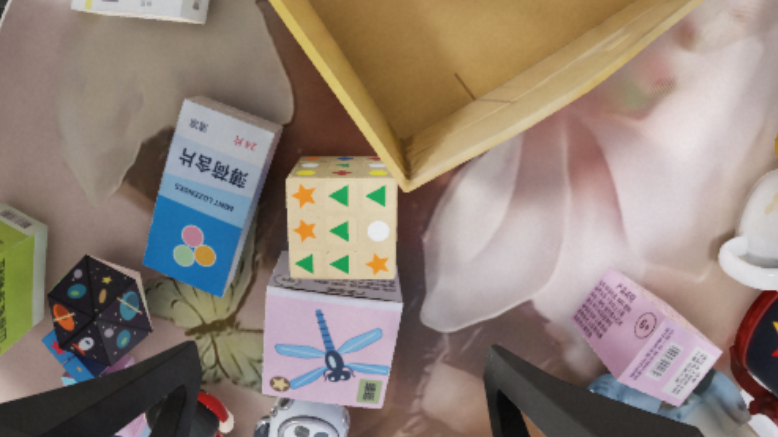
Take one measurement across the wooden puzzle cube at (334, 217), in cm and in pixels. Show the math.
True size ≈ 4.8 cm
Opposite edges: (287, 217), (395, 217)
Size in the image = 395 − 287 = 108 px
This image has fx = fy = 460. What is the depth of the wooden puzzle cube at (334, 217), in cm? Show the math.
Depth = focal length × true size ÷ size in the image = 460 × 4.8 ÷ 108 = 20.4 cm
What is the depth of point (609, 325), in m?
0.23
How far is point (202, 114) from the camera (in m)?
0.22
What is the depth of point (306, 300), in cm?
21.5
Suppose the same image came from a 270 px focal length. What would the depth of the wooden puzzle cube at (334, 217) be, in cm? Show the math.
Depth = focal length × true size ÷ size in the image = 270 × 4.8 ÷ 108 = 12.0 cm
